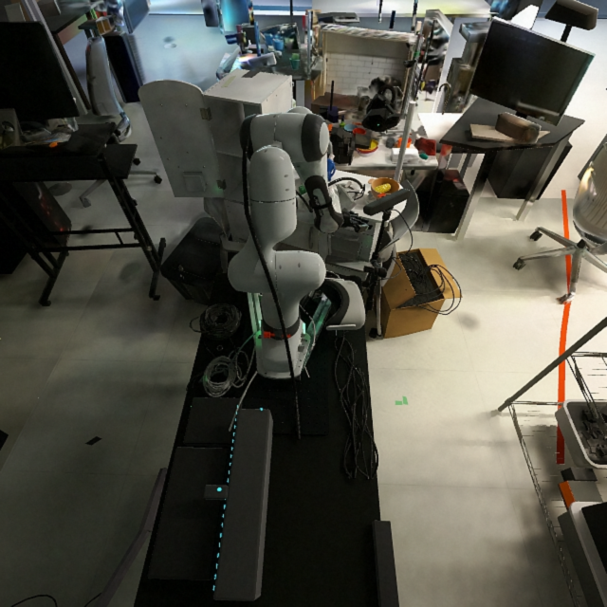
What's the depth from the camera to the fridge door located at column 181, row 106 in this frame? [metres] 1.39
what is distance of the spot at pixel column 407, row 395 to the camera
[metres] 1.92
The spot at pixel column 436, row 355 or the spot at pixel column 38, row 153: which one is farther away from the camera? spot at pixel column 436, row 355
